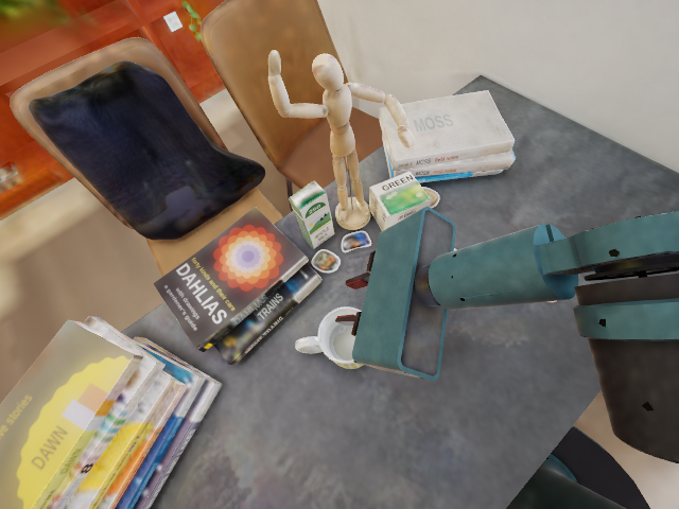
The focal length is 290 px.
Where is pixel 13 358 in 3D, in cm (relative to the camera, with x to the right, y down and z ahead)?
(-151.0, 48.4, 133.0)

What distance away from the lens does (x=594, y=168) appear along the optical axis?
588 mm

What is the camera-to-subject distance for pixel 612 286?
128mm

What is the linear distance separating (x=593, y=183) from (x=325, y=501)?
737mm

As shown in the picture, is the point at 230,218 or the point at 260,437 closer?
the point at 260,437

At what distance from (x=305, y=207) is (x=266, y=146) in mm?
607

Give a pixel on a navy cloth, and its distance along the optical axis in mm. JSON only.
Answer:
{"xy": [114, 145], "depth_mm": 746}

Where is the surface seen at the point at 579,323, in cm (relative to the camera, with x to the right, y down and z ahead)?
(12.1, 3.5, 14.4)

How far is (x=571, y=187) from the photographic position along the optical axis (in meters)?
0.575

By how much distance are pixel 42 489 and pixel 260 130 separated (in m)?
0.904

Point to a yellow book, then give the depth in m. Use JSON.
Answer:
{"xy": [93, 489], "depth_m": 0.372}

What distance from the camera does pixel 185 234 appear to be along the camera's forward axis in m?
0.952

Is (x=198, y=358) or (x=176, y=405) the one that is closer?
(x=176, y=405)

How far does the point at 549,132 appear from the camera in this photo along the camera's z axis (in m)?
0.640

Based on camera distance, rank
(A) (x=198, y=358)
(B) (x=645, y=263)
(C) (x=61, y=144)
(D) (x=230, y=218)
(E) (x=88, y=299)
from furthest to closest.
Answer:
(E) (x=88, y=299) > (D) (x=230, y=218) > (C) (x=61, y=144) > (A) (x=198, y=358) > (B) (x=645, y=263)

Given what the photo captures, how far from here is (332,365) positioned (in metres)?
0.477

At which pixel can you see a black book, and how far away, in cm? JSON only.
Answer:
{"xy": [243, 341], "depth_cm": 47.9}

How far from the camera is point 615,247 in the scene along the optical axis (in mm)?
129

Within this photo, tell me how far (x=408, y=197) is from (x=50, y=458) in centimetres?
61.9

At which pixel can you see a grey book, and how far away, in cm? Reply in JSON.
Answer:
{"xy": [189, 431], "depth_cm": 44.0}

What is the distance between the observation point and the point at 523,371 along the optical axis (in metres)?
0.446
